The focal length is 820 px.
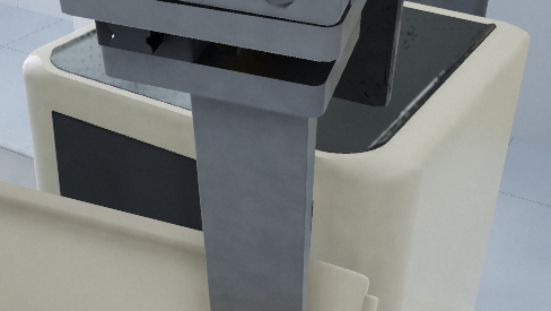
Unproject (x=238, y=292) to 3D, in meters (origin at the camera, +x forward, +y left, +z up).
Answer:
(0.194, 0.009, -0.032)

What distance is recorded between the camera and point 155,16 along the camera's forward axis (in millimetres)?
116

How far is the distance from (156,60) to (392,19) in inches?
5.50

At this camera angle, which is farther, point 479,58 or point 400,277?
point 479,58

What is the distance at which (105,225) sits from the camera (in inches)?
9.39

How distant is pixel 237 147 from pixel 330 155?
4.97 inches

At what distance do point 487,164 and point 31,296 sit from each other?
23.7 cm

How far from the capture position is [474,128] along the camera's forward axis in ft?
1.143

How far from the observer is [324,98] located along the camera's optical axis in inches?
4.91

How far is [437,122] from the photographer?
314 millimetres

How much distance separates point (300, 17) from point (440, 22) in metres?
0.304

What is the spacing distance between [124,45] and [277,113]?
3.8 cm

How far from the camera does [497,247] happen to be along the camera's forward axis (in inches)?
83.03

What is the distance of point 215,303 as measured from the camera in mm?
200

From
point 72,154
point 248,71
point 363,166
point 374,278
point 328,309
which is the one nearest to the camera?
point 248,71

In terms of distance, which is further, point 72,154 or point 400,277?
point 72,154

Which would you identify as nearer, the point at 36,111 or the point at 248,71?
the point at 248,71

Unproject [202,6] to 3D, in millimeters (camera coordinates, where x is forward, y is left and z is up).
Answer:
(112, 10, 21)

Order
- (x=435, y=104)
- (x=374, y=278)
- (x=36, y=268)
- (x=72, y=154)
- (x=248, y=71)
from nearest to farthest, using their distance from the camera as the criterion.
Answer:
1. (x=248, y=71)
2. (x=36, y=268)
3. (x=374, y=278)
4. (x=435, y=104)
5. (x=72, y=154)

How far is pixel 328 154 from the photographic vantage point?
286mm

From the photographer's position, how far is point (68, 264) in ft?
0.784

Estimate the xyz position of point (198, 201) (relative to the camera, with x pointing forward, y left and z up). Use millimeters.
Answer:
(319, 30, -18)

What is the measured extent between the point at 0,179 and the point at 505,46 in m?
0.552
